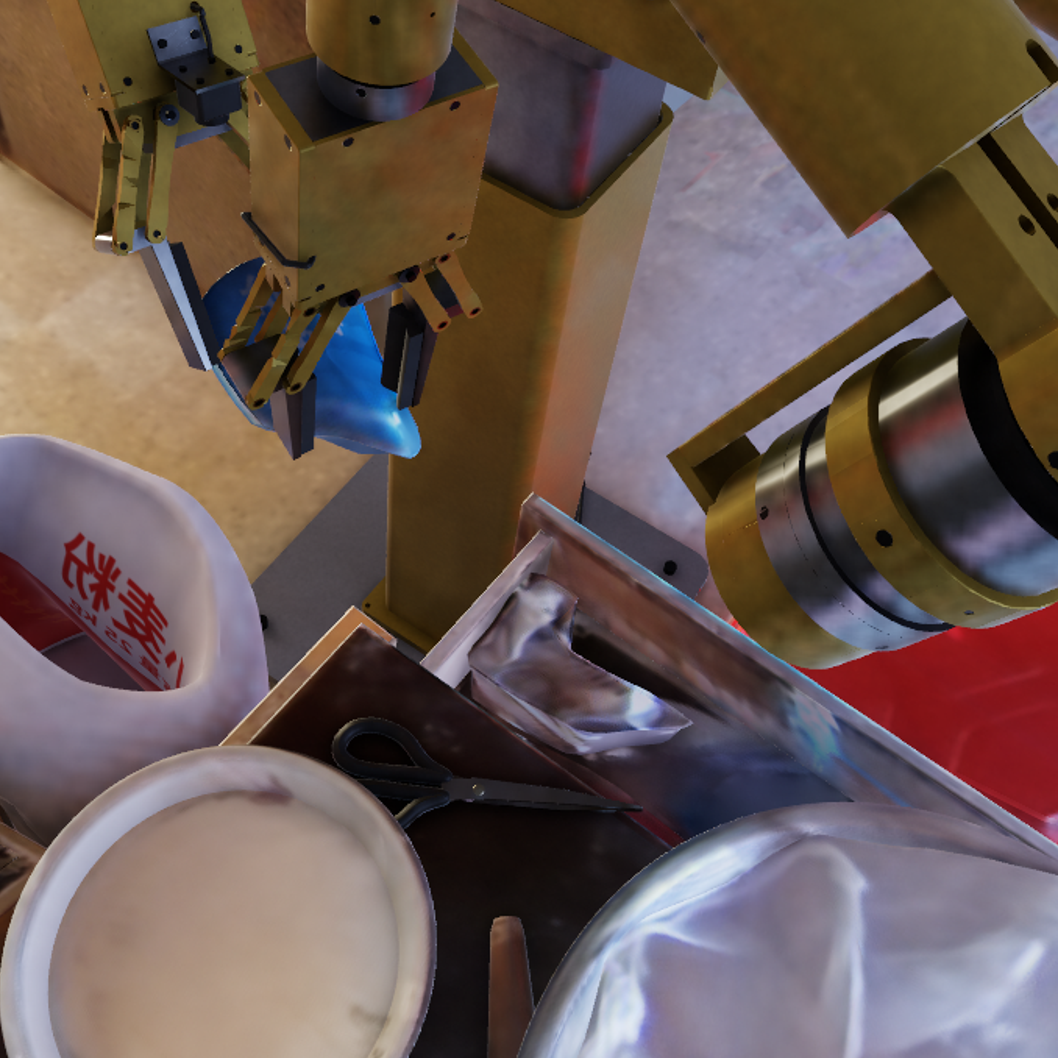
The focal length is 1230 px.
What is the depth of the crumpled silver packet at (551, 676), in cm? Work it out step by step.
Physical size ≈ 12.4 cm
Edges: (496, 616), (616, 747)
Apparent size = √((616 - 496)² + (747 - 616)²) = 178 px
Depth = focal length × physical size / apparent size = 1230 × 12.4 / 178 = 85.7 cm
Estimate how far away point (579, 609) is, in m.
0.939
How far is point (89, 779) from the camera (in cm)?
82.6
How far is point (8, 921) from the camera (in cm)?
77.4
